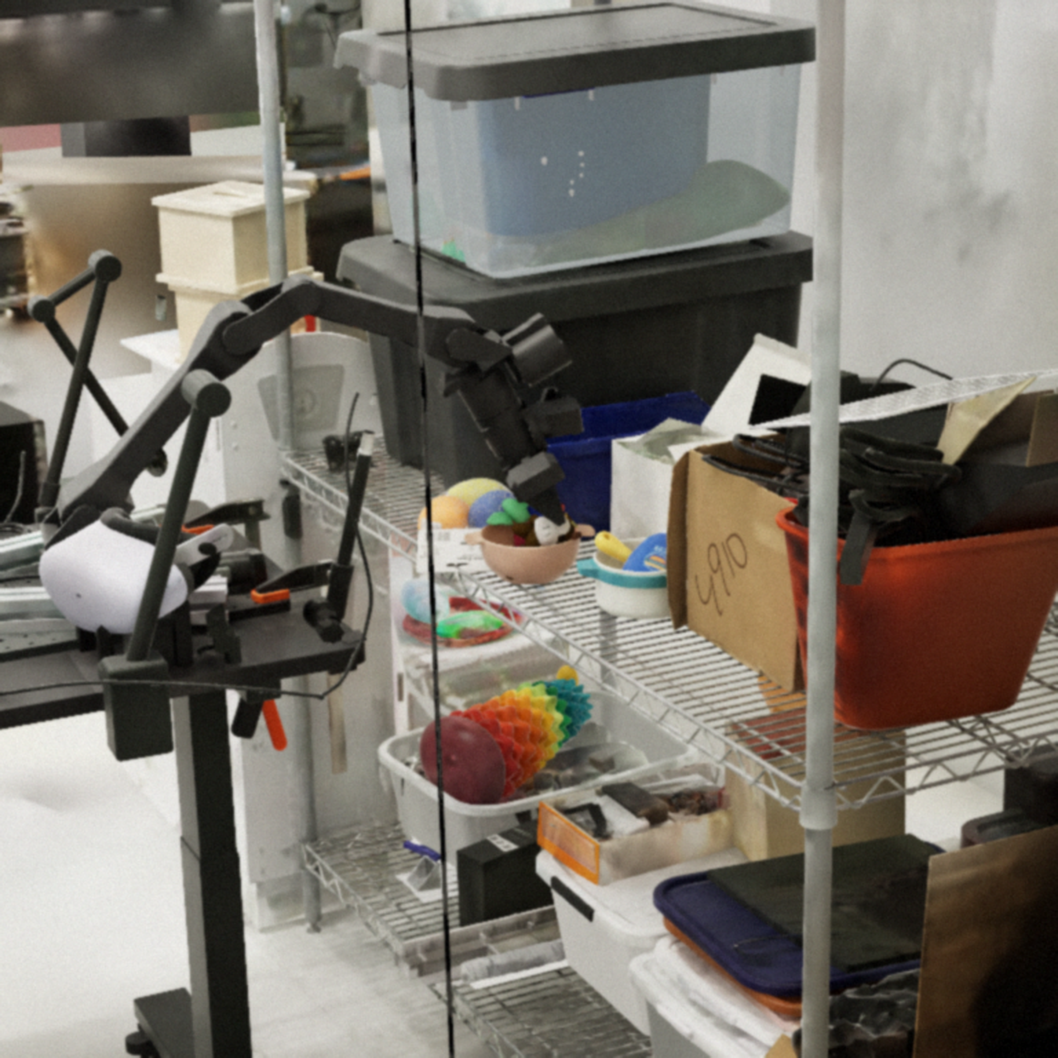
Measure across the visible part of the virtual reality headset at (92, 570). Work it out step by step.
True size ≈ 13.6 cm
Edges: (78, 626), (109, 508)
Apparent size = √((109 − 78)² + (626 − 508)²) = 122 px
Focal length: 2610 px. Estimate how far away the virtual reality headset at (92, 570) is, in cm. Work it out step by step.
Depth = focal length × true size ÷ apparent size = 2610 × 13.6 ÷ 122 = 291.0 cm
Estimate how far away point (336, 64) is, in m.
3.419
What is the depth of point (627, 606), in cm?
293.7
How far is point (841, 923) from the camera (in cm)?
300.9
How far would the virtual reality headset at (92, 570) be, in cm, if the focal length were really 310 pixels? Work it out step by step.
Depth = focal length × true size ÷ apparent size = 310 × 13.6 ÷ 122 = 34.6 cm
